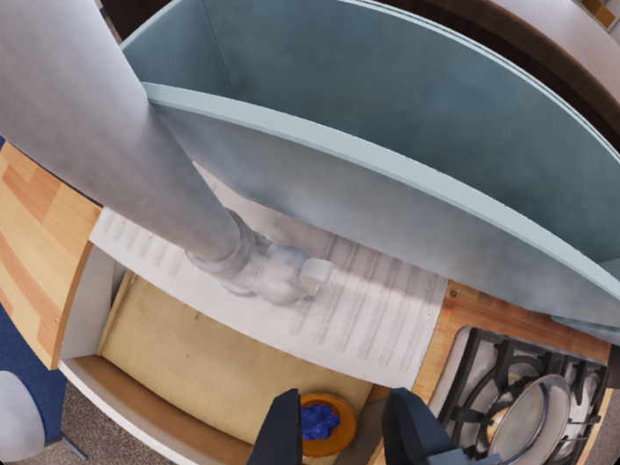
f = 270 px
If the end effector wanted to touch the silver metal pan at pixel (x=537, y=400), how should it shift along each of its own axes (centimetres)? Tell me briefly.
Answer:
Travel 18.4 cm right, 9.0 cm down and 2.2 cm forward.
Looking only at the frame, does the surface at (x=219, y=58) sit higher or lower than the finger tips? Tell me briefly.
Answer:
The surface at (x=219, y=58) is higher in the frame.
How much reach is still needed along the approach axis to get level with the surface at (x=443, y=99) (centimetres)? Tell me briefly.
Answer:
Approximately 1.9 cm.
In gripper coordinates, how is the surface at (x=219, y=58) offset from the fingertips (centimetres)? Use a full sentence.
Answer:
The surface at (x=219, y=58) is 4.9 cm left, 13.1 cm up and 4.2 cm forward.
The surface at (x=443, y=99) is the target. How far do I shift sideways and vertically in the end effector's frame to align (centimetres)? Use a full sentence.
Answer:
It's 3.0 cm right and 11.0 cm up in the gripper's frame.
